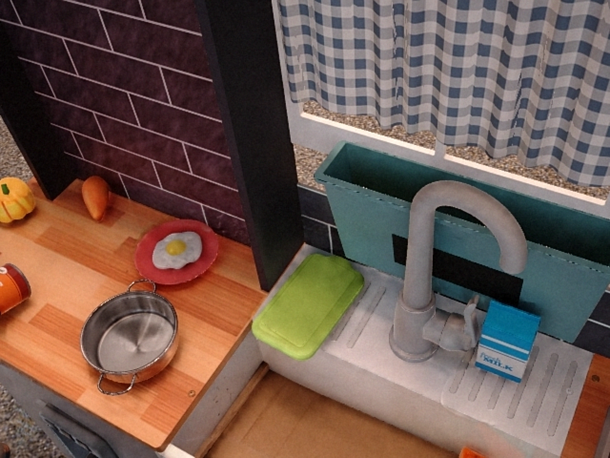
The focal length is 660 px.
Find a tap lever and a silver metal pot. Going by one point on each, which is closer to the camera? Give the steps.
Tap lever: pixel (464, 338), depth ~ 59.8 cm
Silver metal pot: pixel (143, 347), depth ~ 68.2 cm
Depths: 59.8 < 68.2
Closer to the camera: tap lever
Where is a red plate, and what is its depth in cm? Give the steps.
Position in the image: (207, 239)
Opposite edges: (134, 251), (218, 251)
Size in pixels = 218 - 134 = 84 px
Real size ~ 9.7 cm
Depth = focal length * real size / size in pixels = 660 * 9.7 / 84 = 76.2 cm
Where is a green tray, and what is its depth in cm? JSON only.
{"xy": [311, 285], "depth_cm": 70.6}
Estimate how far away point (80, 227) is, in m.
0.807
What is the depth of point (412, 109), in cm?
52.0
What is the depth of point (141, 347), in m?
0.683
